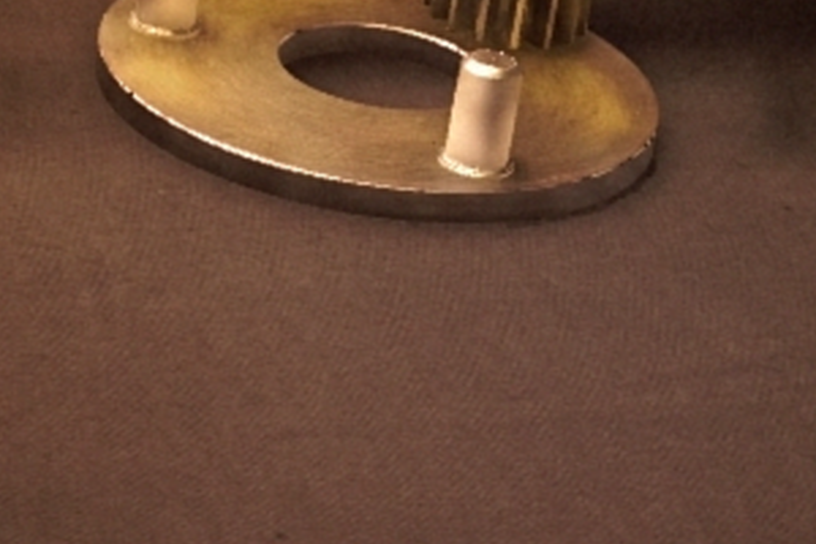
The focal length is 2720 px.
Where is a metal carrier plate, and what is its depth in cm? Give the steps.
Position in the image: (191, 14)
Edges: (98, 31), (652, 149)
Size in pixels = √((652 − 98)² + (149 − 31)²) = 566 px
True size ≈ 13.6 cm
Distance = focal length × true size ÷ size in pixels = 2720 × 13.6 ÷ 566 = 65.4 cm
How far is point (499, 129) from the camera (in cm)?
60.8
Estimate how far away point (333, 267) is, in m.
0.578
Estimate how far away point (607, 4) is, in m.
0.745
